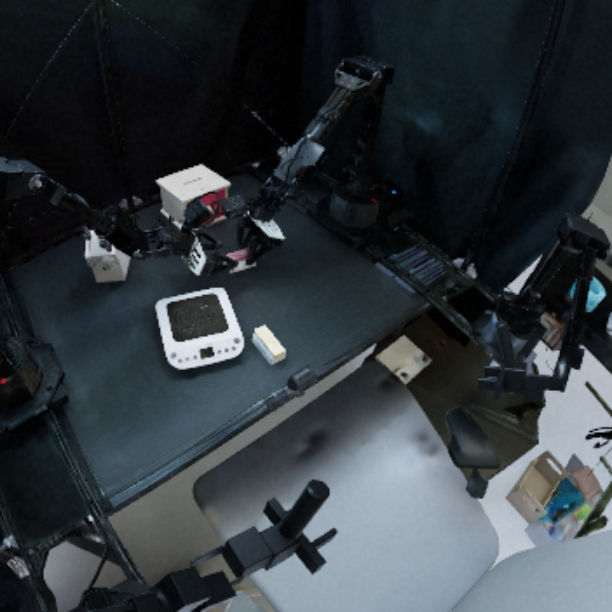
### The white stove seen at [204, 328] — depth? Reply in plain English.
Relative to the camera, the white stove seen at [204, 328] sits at a depth of 0.774 metres.

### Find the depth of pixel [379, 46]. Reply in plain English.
From where the picture was taken, pixel [379, 46] is about 0.935 metres away.

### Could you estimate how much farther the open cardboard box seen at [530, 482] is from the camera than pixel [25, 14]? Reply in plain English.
The depth offset of the open cardboard box seen at [530, 482] relative to pixel [25, 14] is 0.891 metres.

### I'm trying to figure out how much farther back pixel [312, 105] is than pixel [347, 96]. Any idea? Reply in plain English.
Measured from the camera, pixel [312, 105] sits behind pixel [347, 96] by 0.431 metres.

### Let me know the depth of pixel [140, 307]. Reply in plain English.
The camera is separated from pixel [140, 307] by 0.836 metres.

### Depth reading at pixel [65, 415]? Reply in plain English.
From the look of it, pixel [65, 415] is 0.633 metres from the camera.

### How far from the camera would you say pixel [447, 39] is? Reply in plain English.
The distance from the camera to pixel [447, 39] is 0.788 metres.

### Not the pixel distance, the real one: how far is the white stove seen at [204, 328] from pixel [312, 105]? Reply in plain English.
The distance separating the white stove seen at [204, 328] and pixel [312, 105] is roughly 0.851 metres.

